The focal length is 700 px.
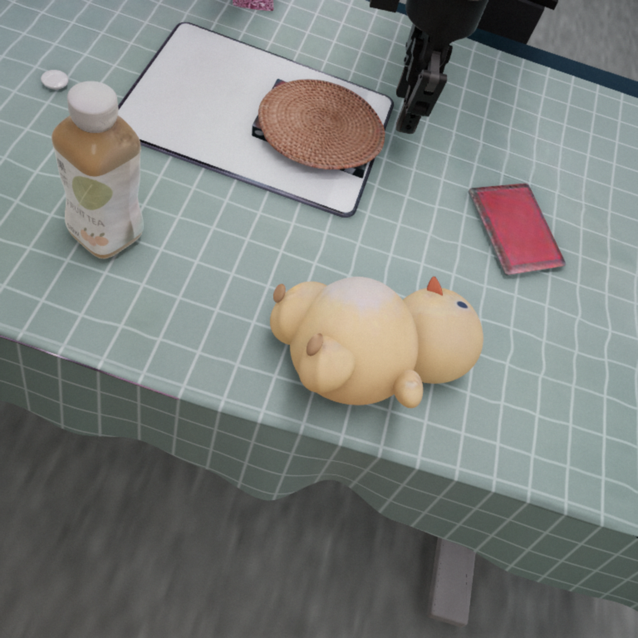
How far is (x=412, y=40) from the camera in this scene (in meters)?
0.741

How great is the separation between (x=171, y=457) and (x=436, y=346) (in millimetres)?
850

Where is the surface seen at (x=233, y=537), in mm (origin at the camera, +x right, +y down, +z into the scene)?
(-156, 400, 1286)

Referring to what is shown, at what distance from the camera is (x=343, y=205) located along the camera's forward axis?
2.588 ft

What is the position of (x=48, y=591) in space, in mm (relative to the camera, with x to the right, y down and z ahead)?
(-454, 458, 1180)

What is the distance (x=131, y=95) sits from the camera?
81.6 centimetres

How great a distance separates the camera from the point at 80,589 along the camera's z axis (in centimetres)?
119.1

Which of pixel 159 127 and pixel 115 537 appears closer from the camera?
pixel 159 127

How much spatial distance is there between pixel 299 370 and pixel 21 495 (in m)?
0.884

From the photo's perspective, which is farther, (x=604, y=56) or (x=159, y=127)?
(x=604, y=56)

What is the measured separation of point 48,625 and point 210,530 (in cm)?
30.2

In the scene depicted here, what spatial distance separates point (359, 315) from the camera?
0.584 meters

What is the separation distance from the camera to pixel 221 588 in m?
1.236

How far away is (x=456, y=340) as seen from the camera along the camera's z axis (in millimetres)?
630

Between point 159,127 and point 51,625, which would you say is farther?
point 51,625

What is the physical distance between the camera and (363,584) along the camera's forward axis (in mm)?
1287

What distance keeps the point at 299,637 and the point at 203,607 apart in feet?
0.573
